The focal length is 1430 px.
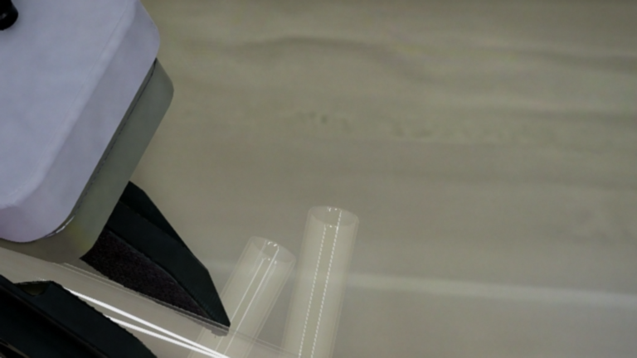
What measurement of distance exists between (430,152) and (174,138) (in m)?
0.078

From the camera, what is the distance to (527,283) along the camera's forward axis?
42.0 centimetres

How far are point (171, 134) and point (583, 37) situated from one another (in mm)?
133

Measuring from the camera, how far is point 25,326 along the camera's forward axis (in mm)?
312

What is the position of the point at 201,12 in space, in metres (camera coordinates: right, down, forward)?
(-0.037, -0.053, 0.451)

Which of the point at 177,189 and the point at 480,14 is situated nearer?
the point at 177,189

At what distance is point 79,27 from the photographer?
0.242 meters

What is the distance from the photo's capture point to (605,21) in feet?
1.496

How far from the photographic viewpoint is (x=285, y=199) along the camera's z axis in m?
0.427

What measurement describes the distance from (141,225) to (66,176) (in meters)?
0.092

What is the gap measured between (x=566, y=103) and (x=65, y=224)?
0.775ft

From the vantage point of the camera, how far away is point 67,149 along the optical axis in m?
0.233

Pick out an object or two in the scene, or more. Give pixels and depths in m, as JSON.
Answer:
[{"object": "clear test tube", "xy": [333, 224], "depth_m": 0.408}]

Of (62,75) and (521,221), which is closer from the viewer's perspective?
(62,75)

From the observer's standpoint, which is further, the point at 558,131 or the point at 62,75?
the point at 558,131

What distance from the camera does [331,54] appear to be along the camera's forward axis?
0.447m

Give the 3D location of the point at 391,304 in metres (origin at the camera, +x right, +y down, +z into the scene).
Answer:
(0.021, 0.036, 0.416)

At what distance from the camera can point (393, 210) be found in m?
0.427
